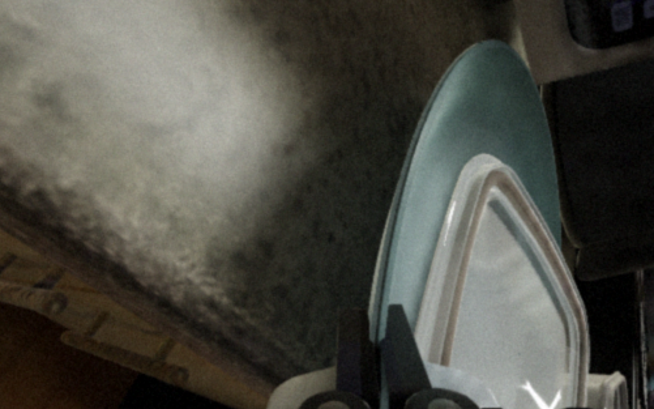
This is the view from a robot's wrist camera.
Checking: how far is point <357, 89> from my camera right now?
152 mm
Between point <606, 337> and point <354, 96>, which is nearer the lens?
point <354, 96>
Can you tell how far point <312, 235> is from the camera?
127 mm
Is point <650, 182> nearer than 100 mm to the camera or not? Yes or no?
no
Depth reading at point <372, 107>?
160 mm
